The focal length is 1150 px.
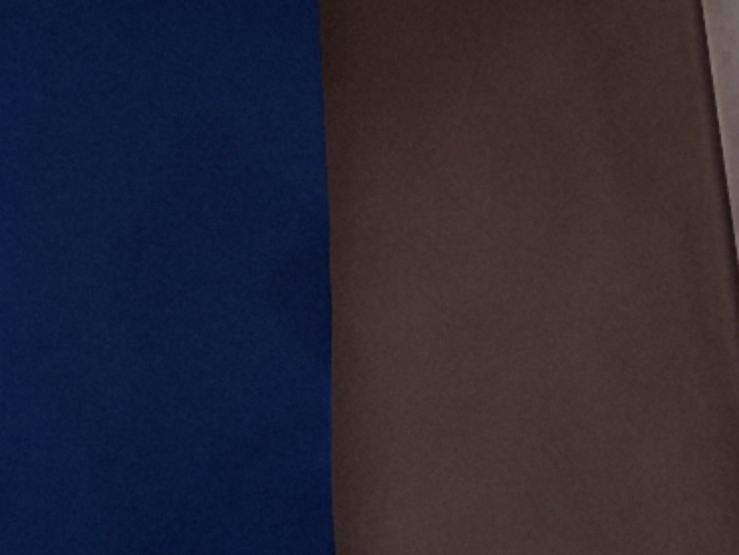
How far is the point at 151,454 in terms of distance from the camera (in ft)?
0.29

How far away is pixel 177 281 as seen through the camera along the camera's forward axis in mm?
96

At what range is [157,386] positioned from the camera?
0.301 ft

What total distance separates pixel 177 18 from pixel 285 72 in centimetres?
1.3

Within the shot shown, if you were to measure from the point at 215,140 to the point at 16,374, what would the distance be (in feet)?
0.10

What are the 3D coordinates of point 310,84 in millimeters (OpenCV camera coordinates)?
(-6, -19, 112)

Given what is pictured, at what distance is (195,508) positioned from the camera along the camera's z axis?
9.2cm

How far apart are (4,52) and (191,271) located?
23 mm

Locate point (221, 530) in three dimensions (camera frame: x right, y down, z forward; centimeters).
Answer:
(-1.2, 2.1, 9.3)

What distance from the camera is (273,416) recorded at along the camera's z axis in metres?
0.10

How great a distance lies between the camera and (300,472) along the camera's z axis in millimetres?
101

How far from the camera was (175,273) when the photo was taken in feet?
0.32

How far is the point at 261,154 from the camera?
106 millimetres

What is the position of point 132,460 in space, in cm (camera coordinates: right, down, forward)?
(-1.9, 1.4, 8.8)

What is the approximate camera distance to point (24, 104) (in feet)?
0.29
